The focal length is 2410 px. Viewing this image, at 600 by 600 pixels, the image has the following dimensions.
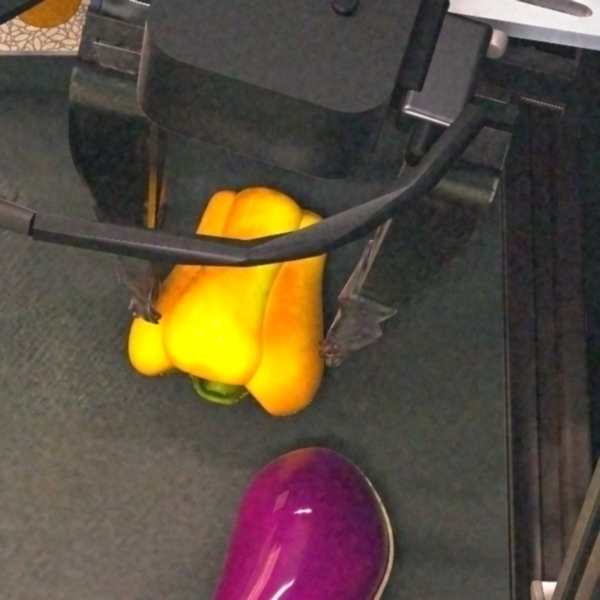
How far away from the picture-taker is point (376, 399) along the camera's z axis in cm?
62.2

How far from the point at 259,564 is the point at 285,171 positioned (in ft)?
0.413

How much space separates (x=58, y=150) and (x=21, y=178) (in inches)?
0.51

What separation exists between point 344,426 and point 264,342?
0.131 feet

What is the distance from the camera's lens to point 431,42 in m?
0.449

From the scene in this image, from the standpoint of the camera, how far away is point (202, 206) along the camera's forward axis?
0.644 metres

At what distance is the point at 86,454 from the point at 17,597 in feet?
0.135

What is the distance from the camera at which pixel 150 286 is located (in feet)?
1.934

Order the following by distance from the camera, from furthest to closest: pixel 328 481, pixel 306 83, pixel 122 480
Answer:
pixel 122 480, pixel 328 481, pixel 306 83

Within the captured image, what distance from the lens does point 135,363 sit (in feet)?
1.984

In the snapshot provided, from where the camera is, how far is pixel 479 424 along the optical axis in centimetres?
61.9

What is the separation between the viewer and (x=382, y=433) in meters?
0.618

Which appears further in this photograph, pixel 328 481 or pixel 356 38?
pixel 328 481

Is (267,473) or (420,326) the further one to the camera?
(420,326)

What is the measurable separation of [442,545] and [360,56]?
0.198m

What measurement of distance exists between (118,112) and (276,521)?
10.5 centimetres

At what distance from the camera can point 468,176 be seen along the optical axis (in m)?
0.541

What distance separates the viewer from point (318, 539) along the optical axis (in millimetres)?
568

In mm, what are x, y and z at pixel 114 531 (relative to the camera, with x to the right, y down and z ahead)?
(-47, 58, 607)

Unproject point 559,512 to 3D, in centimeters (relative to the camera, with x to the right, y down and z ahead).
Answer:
(6.4, 5.2, 59.6)

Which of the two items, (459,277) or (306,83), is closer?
(306,83)

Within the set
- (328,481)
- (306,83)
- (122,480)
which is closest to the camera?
(306,83)

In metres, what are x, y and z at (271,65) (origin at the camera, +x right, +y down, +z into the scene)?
(-0.005, -0.043, 0.437)
